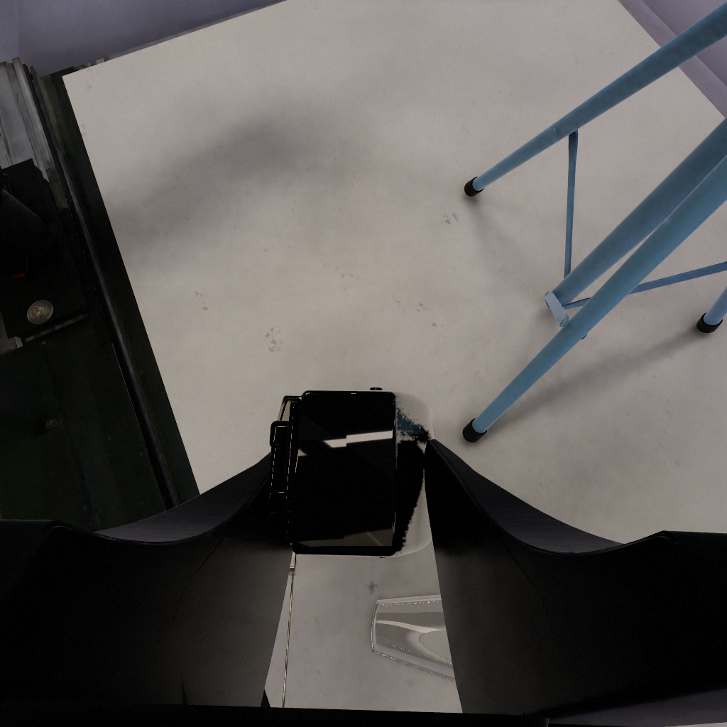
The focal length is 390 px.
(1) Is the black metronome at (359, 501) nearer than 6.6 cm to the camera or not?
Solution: nope
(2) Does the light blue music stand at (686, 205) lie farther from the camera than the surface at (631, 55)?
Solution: nope
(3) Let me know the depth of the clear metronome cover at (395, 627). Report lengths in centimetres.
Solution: The camera sees the clear metronome cover at (395, 627) at a depth of 32.1 cm.
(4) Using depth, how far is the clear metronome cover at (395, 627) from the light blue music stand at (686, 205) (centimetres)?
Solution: The clear metronome cover at (395, 627) and the light blue music stand at (686, 205) sit about 34.4 cm from each other.
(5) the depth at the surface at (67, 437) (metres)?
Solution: The surface at (67, 437) has a depth from the camera of 0.364 m.
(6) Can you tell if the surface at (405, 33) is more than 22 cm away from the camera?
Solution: yep
